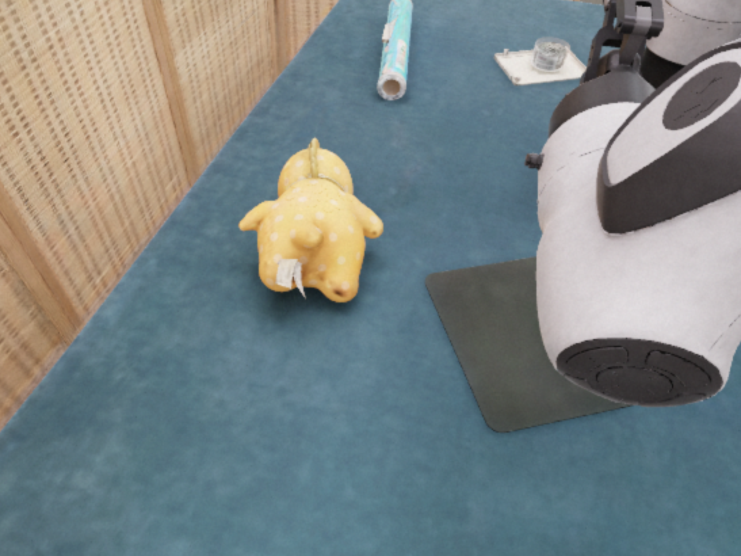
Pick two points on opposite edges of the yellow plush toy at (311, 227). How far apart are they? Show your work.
Actual size ~ 12.1 cm
Edge pixels: (276, 200), (361, 267)
Apparent size = sqrt((361 - 276)**2 + (267 - 200)**2) = 108 px
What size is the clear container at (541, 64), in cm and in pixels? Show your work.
Actual size ~ 5.6 cm
Edge pixels: (534, 49), (566, 59)
Apparent size = sqrt((566 - 534)**2 + (59 - 49)**2) = 34 px
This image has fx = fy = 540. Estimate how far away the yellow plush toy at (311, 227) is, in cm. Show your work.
Depth = focal length * actual size / apparent size = 540 * 12.1 / 108 = 60.5 cm
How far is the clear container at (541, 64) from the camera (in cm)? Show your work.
Depth = focal length * actual size / apparent size = 540 * 5.6 / 34 = 88.9 cm
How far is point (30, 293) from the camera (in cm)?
85.9
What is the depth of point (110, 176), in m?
0.990
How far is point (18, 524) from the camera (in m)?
0.464
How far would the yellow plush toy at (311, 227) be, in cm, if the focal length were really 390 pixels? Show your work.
Depth = focal length * actual size / apparent size = 390 * 12.1 / 108 = 43.7 cm
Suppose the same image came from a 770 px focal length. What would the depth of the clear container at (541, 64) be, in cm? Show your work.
Depth = focal length * actual size / apparent size = 770 * 5.6 / 34 = 126.8 cm
